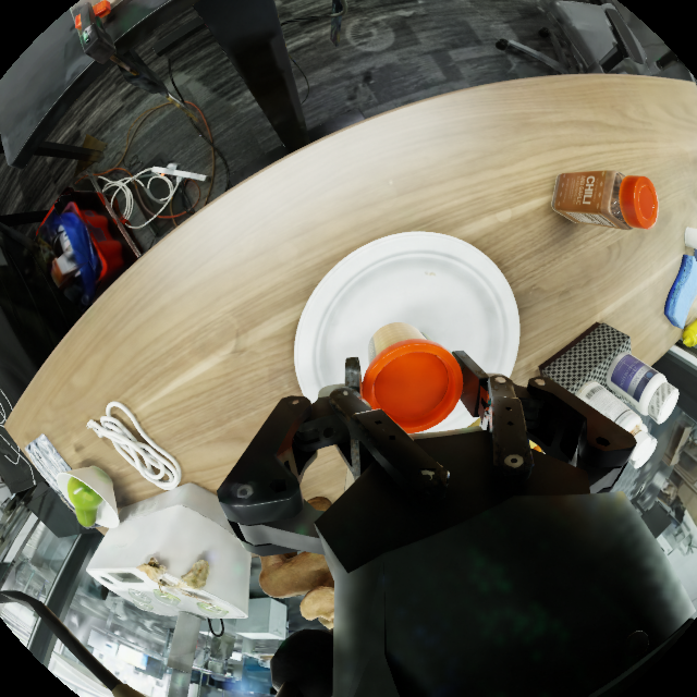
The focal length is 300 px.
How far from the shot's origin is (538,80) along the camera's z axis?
0.178m

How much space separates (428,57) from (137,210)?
5.058ft

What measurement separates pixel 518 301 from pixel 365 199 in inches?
7.16

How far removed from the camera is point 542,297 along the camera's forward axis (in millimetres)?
274

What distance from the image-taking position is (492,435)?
83mm

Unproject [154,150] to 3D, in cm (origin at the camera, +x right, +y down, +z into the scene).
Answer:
(-90.0, -91.5, 98.9)

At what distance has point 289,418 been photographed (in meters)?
0.105

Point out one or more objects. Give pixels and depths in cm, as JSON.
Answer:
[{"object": "office chair", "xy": [504, 45], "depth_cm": 79.5}, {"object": "white rope", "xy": [120, 436], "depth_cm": 28.0}, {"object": "white hydroponic planter", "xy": [186, 540], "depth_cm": 26.4}, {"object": "white bottle", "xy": [636, 383], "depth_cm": 20.4}]

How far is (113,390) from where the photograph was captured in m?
0.284

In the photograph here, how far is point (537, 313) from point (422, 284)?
0.140 metres

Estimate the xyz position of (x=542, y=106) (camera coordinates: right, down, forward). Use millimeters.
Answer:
(196, -245, 191)

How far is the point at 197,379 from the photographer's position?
28.5 centimetres

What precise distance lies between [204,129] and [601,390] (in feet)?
5.069

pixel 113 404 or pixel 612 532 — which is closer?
pixel 612 532

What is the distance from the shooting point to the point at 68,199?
731mm

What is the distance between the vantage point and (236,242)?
23.7 centimetres

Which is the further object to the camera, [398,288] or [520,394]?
[398,288]

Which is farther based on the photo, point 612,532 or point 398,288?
point 398,288
